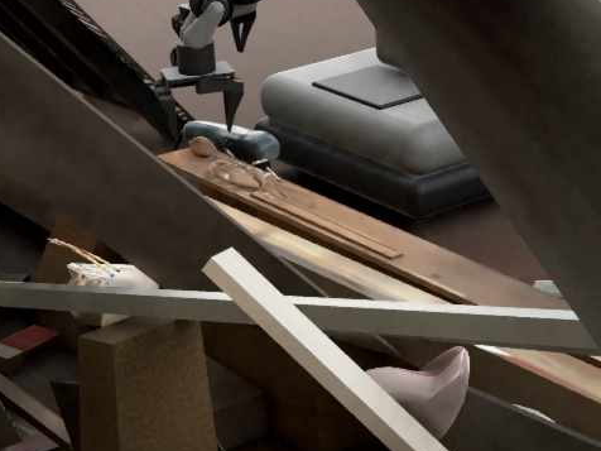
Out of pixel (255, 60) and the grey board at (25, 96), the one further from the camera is pixel (255, 60).
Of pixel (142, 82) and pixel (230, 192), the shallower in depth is pixel (230, 192).
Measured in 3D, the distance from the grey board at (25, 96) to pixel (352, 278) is 1.6 ft.
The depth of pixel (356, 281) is 7.6 ft.
